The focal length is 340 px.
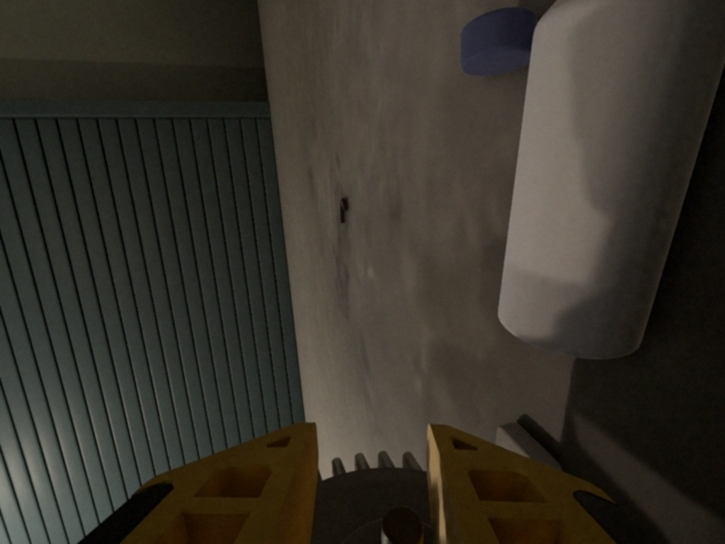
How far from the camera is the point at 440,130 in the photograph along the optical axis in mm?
223

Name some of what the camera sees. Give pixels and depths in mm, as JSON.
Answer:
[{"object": "white cylinder", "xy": [586, 262], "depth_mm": 91}, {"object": "blue bottle cap", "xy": [511, 34], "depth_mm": 129}]

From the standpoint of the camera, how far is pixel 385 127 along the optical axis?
0.312 metres

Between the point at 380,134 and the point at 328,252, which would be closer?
the point at 380,134

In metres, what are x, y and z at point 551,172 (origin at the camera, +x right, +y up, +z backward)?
(0.051, 0.027, -0.092)

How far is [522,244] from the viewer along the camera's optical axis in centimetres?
10.4

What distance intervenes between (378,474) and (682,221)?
0.141 meters

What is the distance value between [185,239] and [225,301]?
394mm

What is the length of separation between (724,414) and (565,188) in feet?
0.263

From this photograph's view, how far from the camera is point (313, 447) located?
82mm

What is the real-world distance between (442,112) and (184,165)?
184.9 cm

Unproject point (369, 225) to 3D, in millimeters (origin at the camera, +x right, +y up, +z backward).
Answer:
(9, 53, -392)

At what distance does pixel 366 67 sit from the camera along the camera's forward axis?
341 millimetres

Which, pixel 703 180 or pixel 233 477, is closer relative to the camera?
pixel 233 477

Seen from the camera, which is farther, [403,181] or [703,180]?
[403,181]

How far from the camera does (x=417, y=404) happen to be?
0.319 m

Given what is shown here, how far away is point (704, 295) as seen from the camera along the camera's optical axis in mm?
98

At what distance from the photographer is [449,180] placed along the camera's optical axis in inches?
8.63
